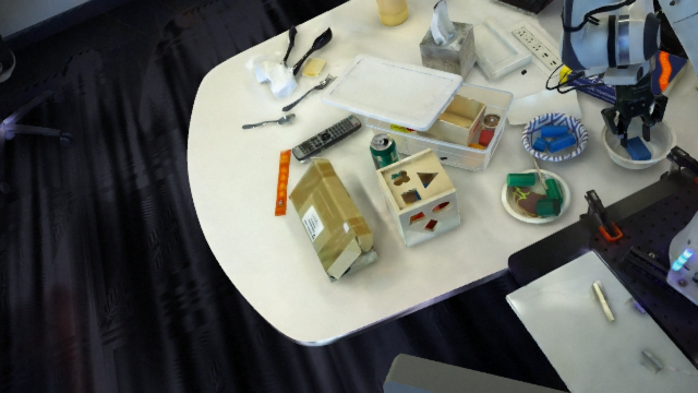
**Along the viewing direction, how far away is the spot at pixel [389, 75]?
[A] 276 cm [B] 154 cm [C] 885 cm [D] 494 cm**
[B] 154 cm

**Guess how far the wooden shape sorter seen at [402, 186] is from the lens.
[A] 130 cm [B] 88 cm**
[A] 130 cm

**What's the depth to the remote control seen at [313, 150]?
[A] 157 cm [B] 296 cm**
[A] 157 cm

**Quick one: depth of the white box lid seen at [365, 81]?
[A] 155 cm [B] 283 cm [C] 85 cm**
[A] 155 cm

**Of the white rectangular tray seen at [500, 49] and the cardboard box seen at [316, 197], which has the smaller depth?
[A] the cardboard box [B] the white rectangular tray**
[A] the cardboard box

**Estimate the true distance between the remote control seen at [313, 150] and the wooden shape sorter seen at [402, 186].
[A] 17 cm [B] 77 cm [C] 36 cm**
[C] 36 cm

